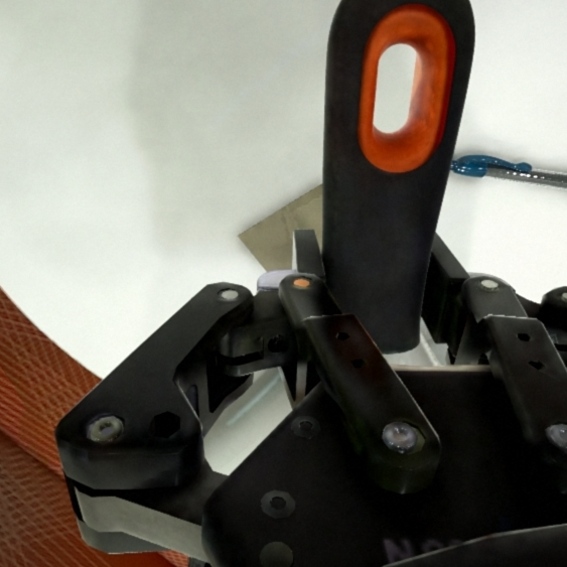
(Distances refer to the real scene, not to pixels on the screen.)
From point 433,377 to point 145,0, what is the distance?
10.21 inches

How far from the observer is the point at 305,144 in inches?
11.91

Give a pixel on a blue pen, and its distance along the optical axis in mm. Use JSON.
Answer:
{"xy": [523, 173], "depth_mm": 305}

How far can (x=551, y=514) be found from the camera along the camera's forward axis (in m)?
0.071

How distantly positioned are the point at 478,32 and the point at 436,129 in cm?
19.3

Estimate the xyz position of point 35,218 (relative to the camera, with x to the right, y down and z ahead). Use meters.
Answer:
(-0.164, -0.043, 0.319)

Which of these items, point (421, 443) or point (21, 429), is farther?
point (21, 429)

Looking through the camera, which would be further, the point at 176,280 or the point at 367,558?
the point at 176,280

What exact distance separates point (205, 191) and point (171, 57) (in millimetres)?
79

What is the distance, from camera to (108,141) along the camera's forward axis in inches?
11.71

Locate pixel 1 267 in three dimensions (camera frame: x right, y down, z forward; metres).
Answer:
(-0.196, -0.011, 0.336)

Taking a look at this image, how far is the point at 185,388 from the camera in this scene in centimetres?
9.7

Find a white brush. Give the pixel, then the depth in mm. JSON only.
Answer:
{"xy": [366, 204], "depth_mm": 133}

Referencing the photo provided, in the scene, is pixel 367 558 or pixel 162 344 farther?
pixel 162 344

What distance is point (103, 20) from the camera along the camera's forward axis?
0.267 m

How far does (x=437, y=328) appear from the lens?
143 millimetres

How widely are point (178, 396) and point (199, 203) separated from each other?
0.246 m

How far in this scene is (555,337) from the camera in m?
0.121

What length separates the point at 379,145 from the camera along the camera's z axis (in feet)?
0.423
